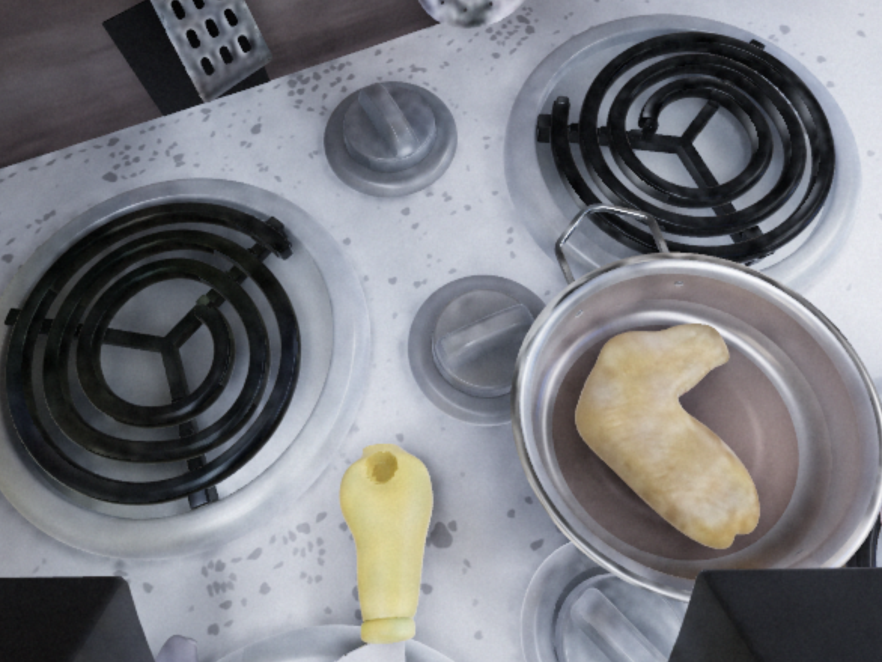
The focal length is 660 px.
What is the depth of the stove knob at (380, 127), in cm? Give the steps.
Actual size ≈ 3.7 cm
Endpoints: (343, 120), (434, 137)
Size in pixels = √((434 - 343)² + (137 - 120)²) = 93 px
Distance from the camera = focal length · actual size / size in pixels = 660 · 3.7 / 93 = 26.3 cm
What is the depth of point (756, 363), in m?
0.218
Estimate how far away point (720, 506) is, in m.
0.183
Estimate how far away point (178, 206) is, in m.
0.239
